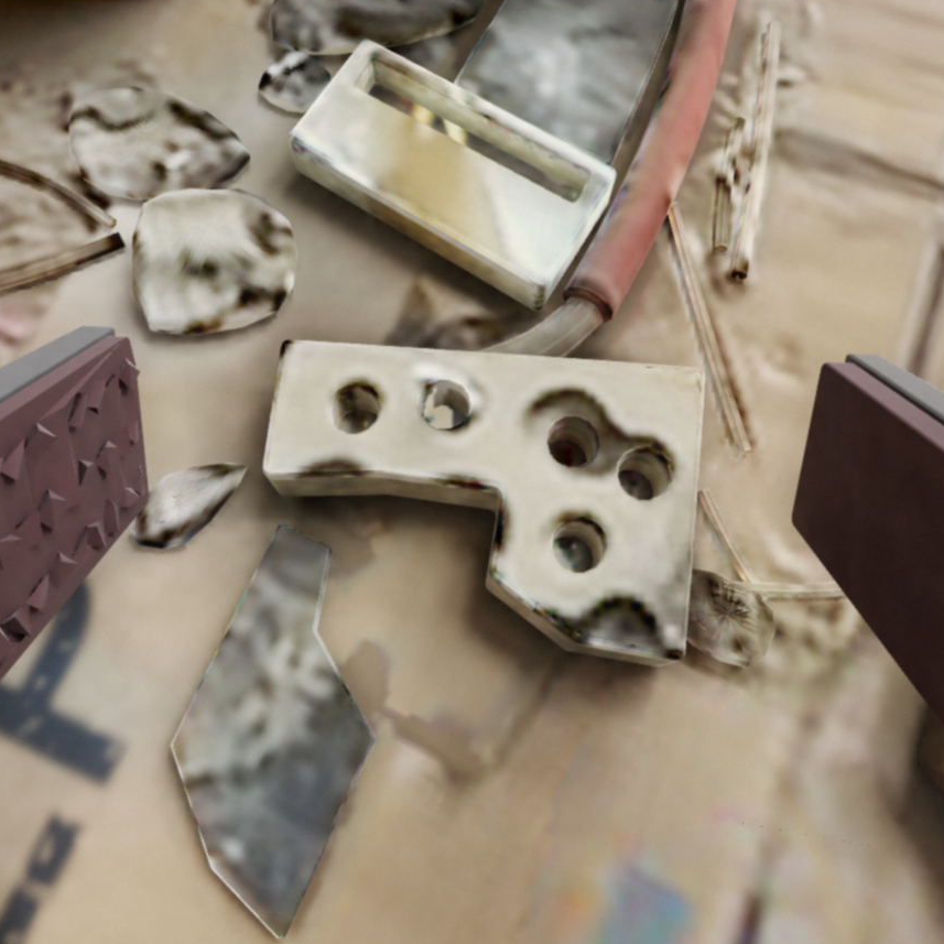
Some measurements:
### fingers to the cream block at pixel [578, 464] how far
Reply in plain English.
Something like 2.5 centimeters.

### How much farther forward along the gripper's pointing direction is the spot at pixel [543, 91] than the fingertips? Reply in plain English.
Approx. 5.2 centimeters.

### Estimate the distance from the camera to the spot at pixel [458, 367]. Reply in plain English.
The camera is 11.1 centimeters from the spot at pixel [458, 367].

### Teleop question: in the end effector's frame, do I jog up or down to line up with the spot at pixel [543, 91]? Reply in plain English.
To aim directly at the spot at pixel [543, 91], the end effector must shift, in its own frame, up.

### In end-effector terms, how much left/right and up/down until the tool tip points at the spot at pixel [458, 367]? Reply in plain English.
0.2 centimeters to the left and 0.3 centimeters up, then it's aligned.

